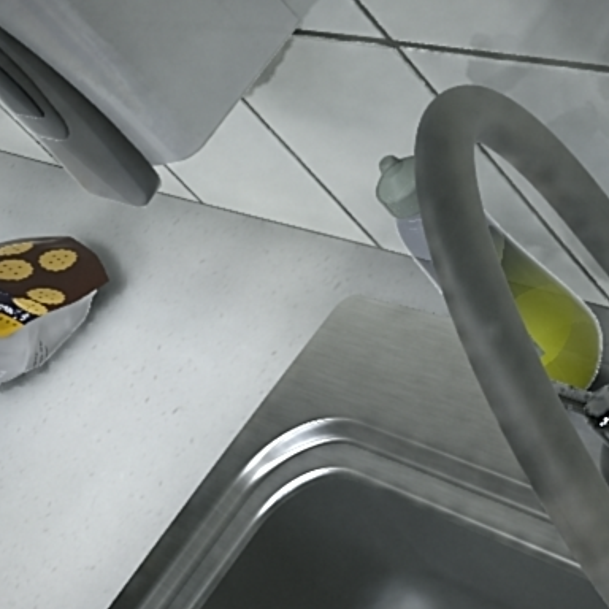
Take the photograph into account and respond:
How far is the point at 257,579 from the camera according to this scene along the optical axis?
3.554ft

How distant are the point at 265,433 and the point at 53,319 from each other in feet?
0.810

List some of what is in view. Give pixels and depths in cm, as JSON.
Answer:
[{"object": "dispenser", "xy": [40, 100], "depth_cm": 89.9}, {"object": "faucet spout", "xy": [586, 497], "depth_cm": 50.2}]

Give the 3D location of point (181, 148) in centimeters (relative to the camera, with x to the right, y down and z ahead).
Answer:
(-5.7, -7.2, 90.6)

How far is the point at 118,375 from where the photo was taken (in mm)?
1250

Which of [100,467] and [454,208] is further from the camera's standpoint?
[100,467]

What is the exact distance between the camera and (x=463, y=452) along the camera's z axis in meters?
0.987

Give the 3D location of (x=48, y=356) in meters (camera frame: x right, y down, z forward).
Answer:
(-0.171, 0.034, 1.312)

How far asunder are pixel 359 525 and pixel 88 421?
0.230 m

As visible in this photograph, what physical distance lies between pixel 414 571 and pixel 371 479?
0.307 feet

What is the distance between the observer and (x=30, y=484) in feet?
4.044

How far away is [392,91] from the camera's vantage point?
36.48 inches

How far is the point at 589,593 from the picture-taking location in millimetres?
918

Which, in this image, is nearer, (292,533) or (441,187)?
(441,187)

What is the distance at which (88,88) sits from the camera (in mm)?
891

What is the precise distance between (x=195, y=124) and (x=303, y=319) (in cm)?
27.7

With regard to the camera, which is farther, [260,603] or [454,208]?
[260,603]

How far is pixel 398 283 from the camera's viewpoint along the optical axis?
1.123 meters
